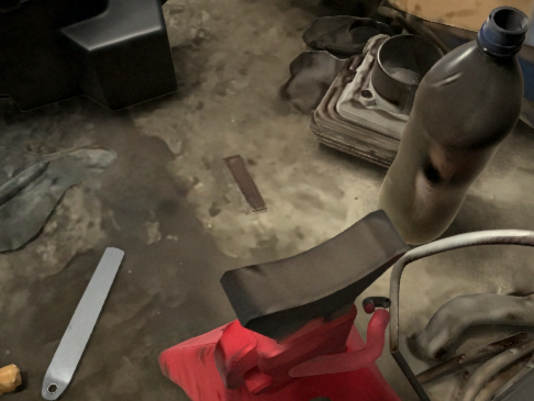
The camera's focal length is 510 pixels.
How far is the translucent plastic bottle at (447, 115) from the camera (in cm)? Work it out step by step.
Physical span ≈ 8.1 cm
Endpoints: (415, 94), (497, 149)
Span in pixels = √((497 - 415)² + (149 - 94)²) = 99 px
Distance from the camera = focal length · physical span / span in pixels = 510 · 8.1 / 99 = 41.7 cm
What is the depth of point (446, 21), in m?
0.528
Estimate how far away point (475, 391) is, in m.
0.495
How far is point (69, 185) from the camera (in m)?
0.599
